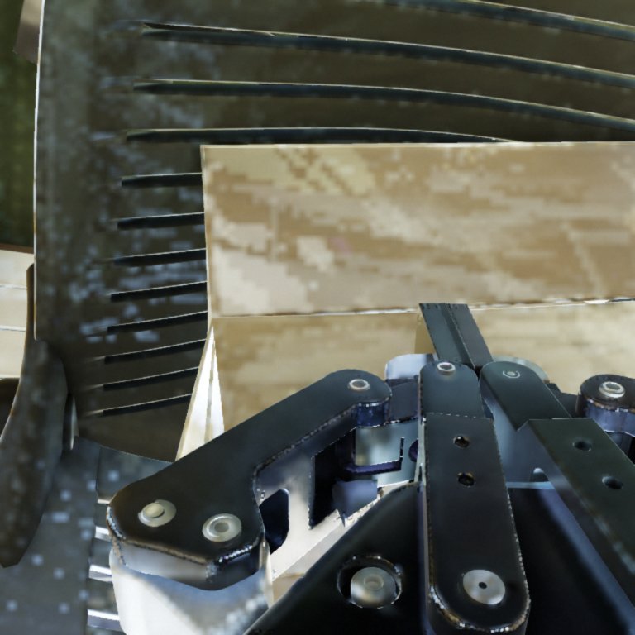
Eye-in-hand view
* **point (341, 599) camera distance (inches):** 3
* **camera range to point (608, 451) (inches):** 4
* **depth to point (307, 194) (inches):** 12
